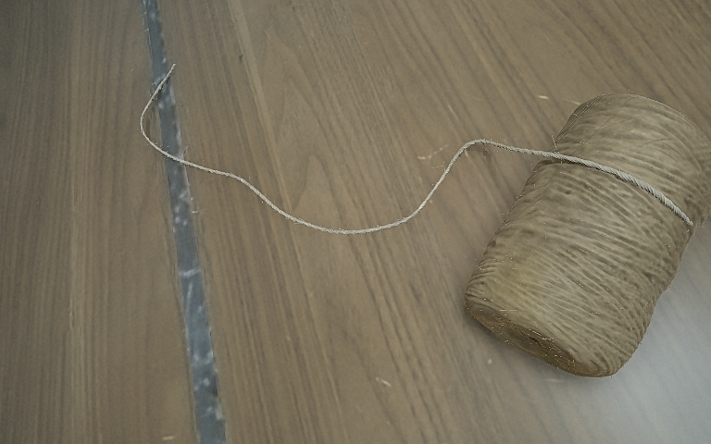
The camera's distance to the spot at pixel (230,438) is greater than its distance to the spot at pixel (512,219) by 6.8 centimeters.
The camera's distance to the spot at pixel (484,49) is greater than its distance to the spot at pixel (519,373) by 7.8 centimeters.
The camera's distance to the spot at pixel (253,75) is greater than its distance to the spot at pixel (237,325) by 7.8 centimeters.
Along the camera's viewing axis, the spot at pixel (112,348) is 34.6 centimeters out.
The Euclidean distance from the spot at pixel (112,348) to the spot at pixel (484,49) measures 30.6 centimeters.
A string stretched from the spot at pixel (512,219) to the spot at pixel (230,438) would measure 19.4 centimeters.
